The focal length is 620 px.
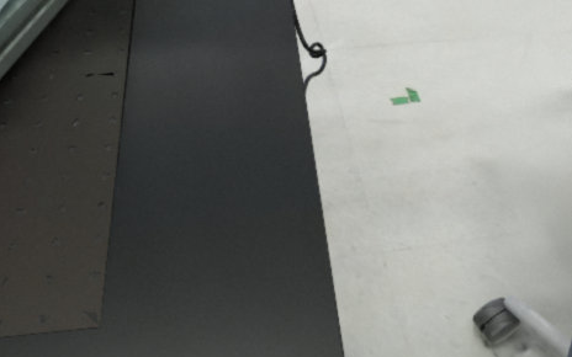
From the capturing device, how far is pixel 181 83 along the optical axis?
19.41 inches

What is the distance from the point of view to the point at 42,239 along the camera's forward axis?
1.315 ft

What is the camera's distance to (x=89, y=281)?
1.261ft

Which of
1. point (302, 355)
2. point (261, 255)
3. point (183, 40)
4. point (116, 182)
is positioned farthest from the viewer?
point (183, 40)

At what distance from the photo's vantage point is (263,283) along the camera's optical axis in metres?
0.387

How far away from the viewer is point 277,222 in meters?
0.414

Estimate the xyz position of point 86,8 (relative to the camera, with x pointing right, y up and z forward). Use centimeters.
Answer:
(-17.3, 14.8, 53.9)

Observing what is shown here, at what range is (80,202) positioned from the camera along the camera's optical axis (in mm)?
418

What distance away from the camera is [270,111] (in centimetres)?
47.6

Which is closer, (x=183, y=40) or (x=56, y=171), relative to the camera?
(x=56, y=171)

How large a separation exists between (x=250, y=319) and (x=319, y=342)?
4.3 centimetres

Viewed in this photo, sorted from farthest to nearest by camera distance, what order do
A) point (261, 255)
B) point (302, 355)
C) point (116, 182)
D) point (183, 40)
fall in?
1. point (183, 40)
2. point (116, 182)
3. point (261, 255)
4. point (302, 355)

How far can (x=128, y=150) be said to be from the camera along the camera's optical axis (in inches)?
17.68

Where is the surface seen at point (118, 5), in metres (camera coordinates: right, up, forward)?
(-0.146, 0.152, 0.542)

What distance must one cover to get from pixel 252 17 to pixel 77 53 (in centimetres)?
15.1

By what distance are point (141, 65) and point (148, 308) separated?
0.214 m

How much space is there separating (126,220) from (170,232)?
0.031 metres

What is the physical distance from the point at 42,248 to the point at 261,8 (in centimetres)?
28.4

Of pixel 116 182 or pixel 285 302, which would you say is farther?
pixel 116 182

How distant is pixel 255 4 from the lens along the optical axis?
559mm

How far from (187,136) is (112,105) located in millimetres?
64

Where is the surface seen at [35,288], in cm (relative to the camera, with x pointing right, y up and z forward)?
(-14.8, -6.5, 38.1)
